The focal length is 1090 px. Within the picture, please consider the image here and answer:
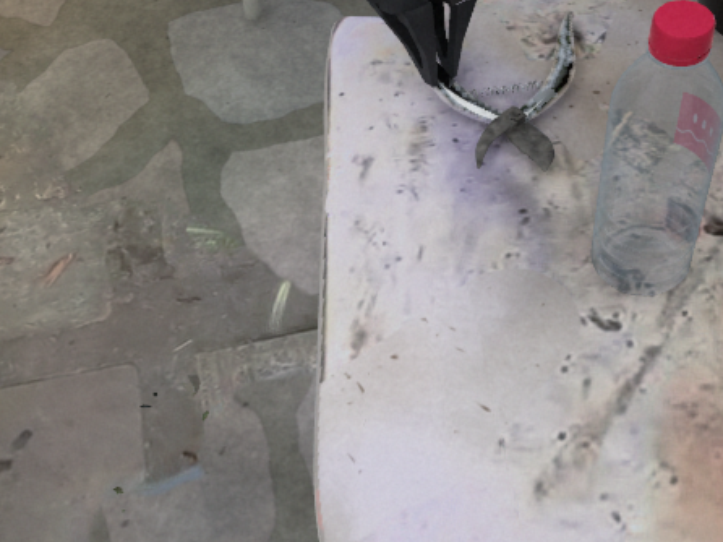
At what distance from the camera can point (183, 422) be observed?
145.8 centimetres

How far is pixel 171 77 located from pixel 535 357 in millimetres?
1371

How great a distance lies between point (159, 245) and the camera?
165.9 cm

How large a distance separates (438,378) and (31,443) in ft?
3.118

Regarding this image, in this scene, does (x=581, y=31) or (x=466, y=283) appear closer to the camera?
(x=466, y=283)

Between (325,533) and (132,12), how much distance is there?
1.603m

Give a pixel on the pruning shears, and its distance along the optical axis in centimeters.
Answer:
(553, 86), 79.1 centimeters

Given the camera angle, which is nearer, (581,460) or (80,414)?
(581,460)

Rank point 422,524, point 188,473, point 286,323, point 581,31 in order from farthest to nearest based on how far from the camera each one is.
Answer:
point 286,323 > point 188,473 > point 581,31 > point 422,524

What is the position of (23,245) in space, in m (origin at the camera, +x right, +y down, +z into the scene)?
(-0.519, -0.038, 1.683)

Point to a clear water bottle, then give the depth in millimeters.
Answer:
(660, 223), 622 millimeters

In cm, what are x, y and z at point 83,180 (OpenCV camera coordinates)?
(-44.6, -14.4, 176.0)

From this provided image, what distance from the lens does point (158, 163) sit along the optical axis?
1.771 metres

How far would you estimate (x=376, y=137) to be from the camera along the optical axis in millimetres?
793

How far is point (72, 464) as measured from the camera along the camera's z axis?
1.432 meters

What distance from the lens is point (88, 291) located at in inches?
63.58

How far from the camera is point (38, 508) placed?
1395 millimetres

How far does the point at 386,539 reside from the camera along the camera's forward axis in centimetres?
59.6

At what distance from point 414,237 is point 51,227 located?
110.1 centimetres
